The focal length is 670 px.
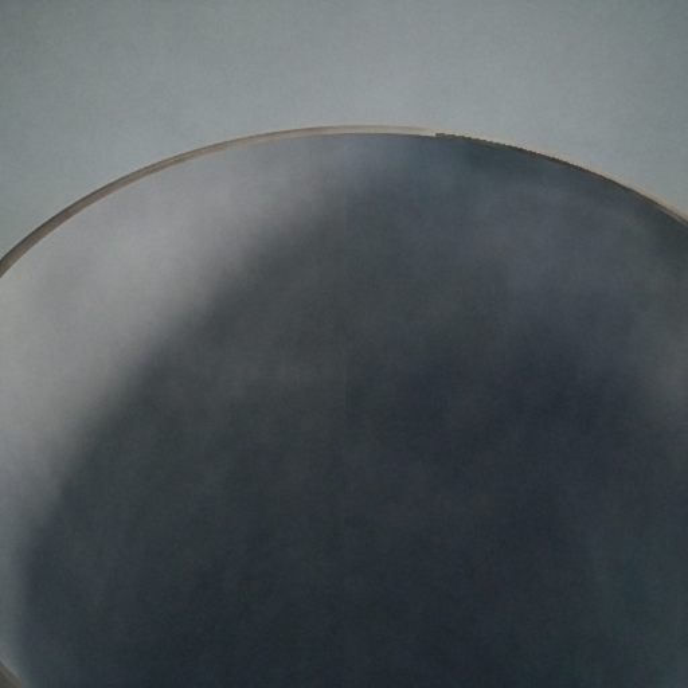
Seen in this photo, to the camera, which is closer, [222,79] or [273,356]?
[273,356]

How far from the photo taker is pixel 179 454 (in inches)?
2.77

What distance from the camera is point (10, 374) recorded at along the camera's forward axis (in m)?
0.04

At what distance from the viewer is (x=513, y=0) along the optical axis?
288 mm

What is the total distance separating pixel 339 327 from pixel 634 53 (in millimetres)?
283

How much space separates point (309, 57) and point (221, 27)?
0.05 meters

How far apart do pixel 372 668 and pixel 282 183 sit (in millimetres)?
112

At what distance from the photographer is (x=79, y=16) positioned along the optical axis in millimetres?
340

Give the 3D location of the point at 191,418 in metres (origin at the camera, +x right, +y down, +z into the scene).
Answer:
(-0.016, 0.008, 0.069)

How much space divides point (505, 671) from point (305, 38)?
29.8cm

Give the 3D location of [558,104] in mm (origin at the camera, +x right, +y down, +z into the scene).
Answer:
(101, -113, 313)

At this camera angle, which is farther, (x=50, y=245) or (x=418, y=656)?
(x=418, y=656)

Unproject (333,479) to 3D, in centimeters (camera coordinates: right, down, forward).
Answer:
(-0.1, 1.8, 9.0)

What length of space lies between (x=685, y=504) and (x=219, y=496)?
51mm

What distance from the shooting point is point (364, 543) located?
10.2 cm

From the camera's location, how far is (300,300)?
68mm

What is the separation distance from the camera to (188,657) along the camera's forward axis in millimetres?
91

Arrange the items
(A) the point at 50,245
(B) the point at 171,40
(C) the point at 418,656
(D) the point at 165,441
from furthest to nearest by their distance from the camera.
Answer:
(B) the point at 171,40
(C) the point at 418,656
(D) the point at 165,441
(A) the point at 50,245

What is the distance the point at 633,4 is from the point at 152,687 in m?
0.31

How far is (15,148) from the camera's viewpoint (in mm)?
409

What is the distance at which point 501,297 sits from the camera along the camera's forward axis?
0.06m

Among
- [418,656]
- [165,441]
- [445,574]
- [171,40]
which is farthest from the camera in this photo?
[171,40]

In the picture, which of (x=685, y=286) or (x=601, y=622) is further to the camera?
(x=601, y=622)
